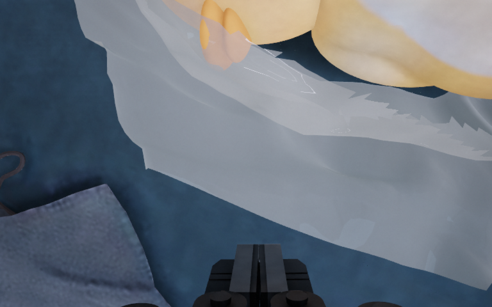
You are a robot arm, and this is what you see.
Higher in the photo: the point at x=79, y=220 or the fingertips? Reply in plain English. The point at x=79, y=220 is higher in the photo.
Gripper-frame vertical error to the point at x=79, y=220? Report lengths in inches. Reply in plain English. For the arm to point straight at the point at x=79, y=220, its up/down shift in the tool frame is 0.7 inches down.
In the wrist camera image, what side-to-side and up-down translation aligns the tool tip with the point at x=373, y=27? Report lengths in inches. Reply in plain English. Before approaching the point at x=373, y=27, the arm must first move 1.5 inches right and 3.1 inches up.
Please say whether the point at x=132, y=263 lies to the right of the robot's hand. No.
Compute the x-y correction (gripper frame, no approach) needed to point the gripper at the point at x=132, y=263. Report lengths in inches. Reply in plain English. To line the gripper up with the point at x=132, y=263 in its own frame, it should move 2.8 inches left and 1.8 inches down.
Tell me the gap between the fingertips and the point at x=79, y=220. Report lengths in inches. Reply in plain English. The point at x=79, y=220 sits 6.2 inches from the gripper's fingertips.
